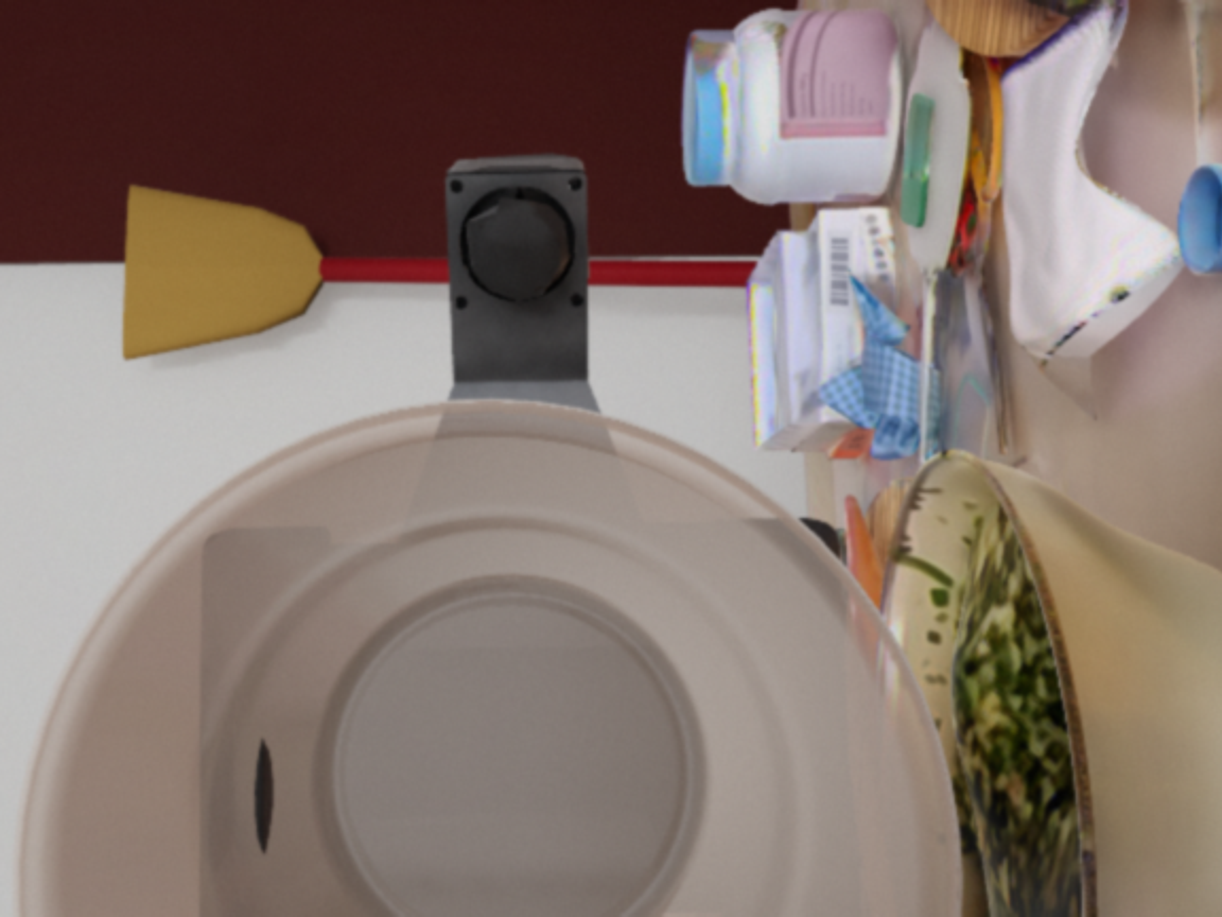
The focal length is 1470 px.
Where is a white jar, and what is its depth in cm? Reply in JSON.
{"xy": [822, 130], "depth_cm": 87.0}
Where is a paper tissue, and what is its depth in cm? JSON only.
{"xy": [1097, 262], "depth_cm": 48.3}
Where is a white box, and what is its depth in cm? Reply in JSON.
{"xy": [781, 344], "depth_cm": 95.4}
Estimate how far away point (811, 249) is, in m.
0.89
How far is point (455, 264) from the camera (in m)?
0.26
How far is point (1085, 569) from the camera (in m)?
0.38
